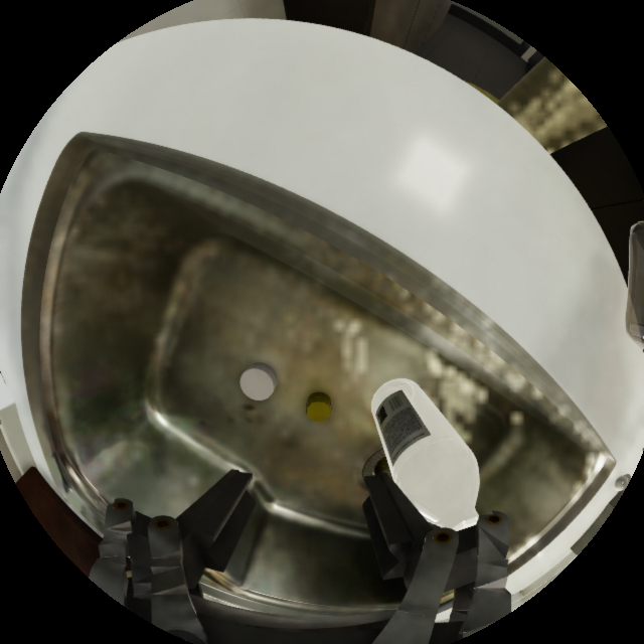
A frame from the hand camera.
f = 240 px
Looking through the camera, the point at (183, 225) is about 18.4cm away.
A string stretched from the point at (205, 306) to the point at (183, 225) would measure 10.5cm.
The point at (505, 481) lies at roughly 24.2cm from the camera.
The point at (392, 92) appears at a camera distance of 5.2cm.
